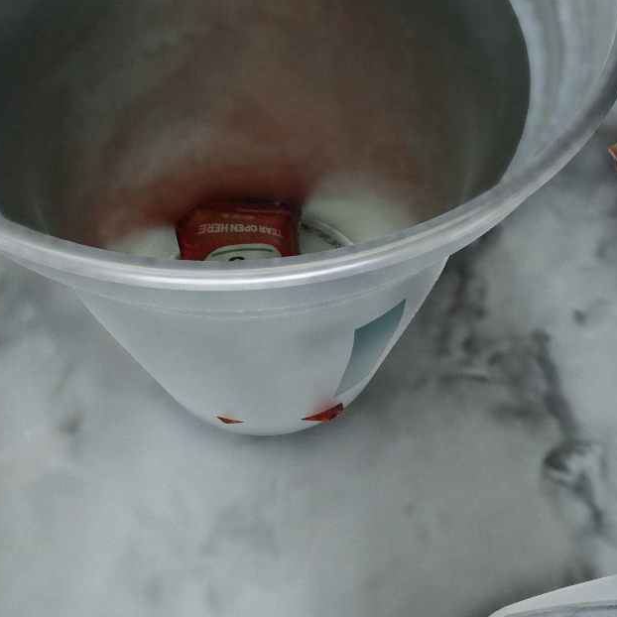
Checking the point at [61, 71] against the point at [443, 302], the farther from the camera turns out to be the point at [443, 302].
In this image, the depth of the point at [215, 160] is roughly 18.4 centimeters.
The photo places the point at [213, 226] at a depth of 19.2 centimeters.
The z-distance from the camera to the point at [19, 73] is 11.3 centimeters.
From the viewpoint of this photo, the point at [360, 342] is 11.7 centimeters away.
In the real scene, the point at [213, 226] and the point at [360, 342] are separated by 8.7 centimeters, point to point.
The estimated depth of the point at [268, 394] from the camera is 13.2 centimeters.
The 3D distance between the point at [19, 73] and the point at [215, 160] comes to 7.4 centimeters.
